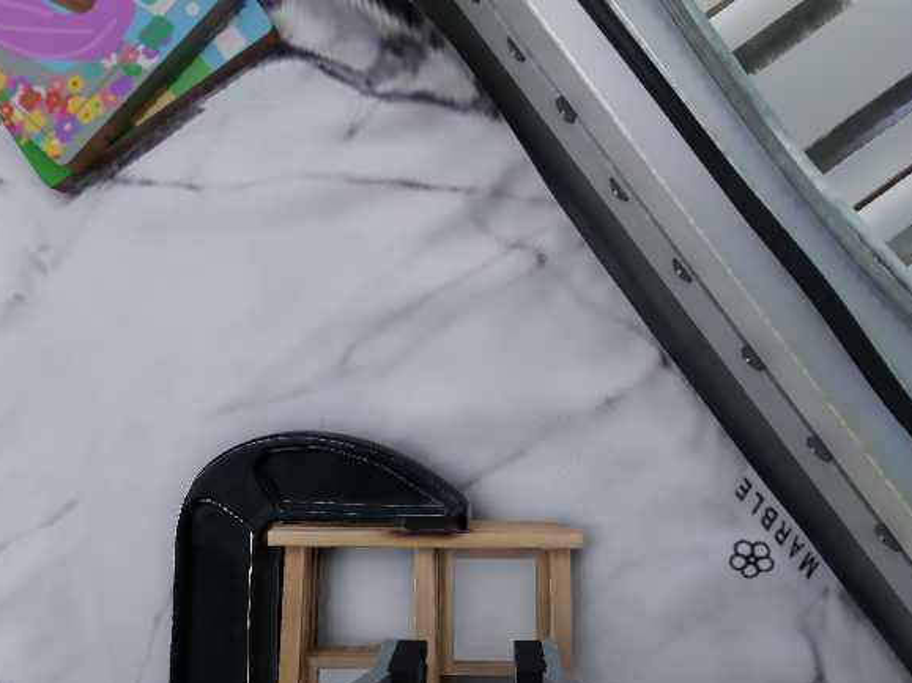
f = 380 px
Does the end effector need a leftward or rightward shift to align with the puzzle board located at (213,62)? left
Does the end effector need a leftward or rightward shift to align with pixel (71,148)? left
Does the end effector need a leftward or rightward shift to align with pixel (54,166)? left
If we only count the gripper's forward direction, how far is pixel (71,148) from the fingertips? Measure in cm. about 5.3 centimetres
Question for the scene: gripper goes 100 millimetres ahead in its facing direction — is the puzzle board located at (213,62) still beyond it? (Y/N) N
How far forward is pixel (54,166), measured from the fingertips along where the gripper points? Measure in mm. about 61 millimetres
